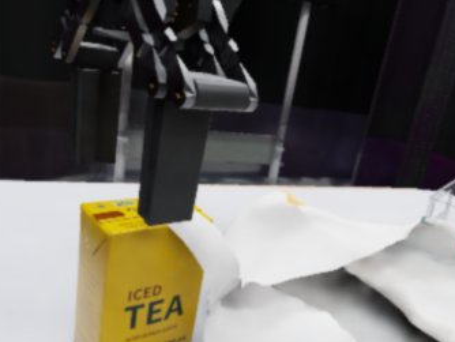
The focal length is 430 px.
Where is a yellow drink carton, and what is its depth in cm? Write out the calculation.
Pixel: (161, 278)
Edge pixels: (76, 292), (198, 299)
Size in the image = √((198 − 76)² + (299 − 292)²) = 122 px
True size ≈ 7.2 cm
Depth = focal length × true size / size in the image = 430 × 7.2 / 122 = 25.4 cm
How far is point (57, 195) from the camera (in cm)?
50.4
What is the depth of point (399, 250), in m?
0.389
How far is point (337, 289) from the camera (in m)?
0.398
